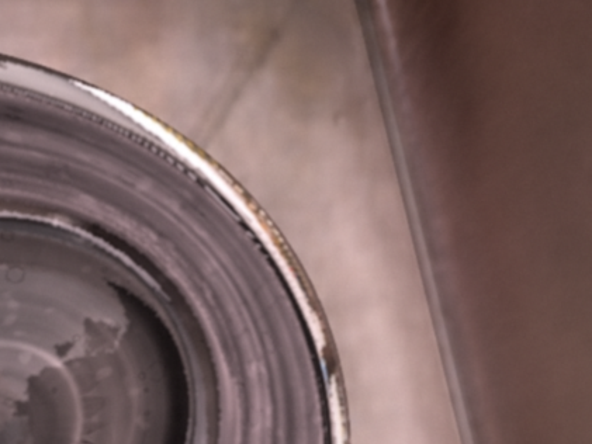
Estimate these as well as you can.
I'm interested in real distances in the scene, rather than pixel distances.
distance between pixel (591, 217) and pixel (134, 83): 17.8 centimetres.
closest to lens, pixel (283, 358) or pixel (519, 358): Pixel (283, 358).
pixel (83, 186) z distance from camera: 13.5 centimetres.
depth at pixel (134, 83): 17.5 centimetres.
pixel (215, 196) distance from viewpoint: 11.3 centimetres.
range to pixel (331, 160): 20.6 centimetres.
